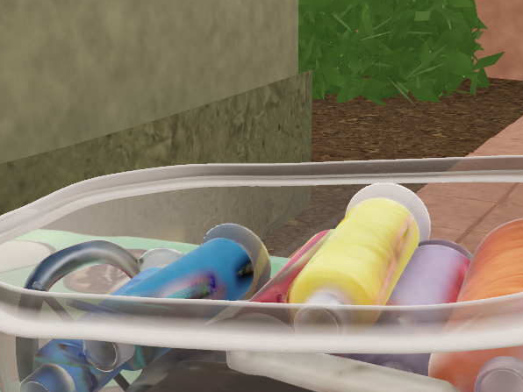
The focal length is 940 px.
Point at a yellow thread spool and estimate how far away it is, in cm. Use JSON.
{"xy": [380, 240], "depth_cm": 21.4}
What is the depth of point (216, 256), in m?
0.246
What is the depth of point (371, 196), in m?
0.245
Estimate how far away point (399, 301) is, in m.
0.205
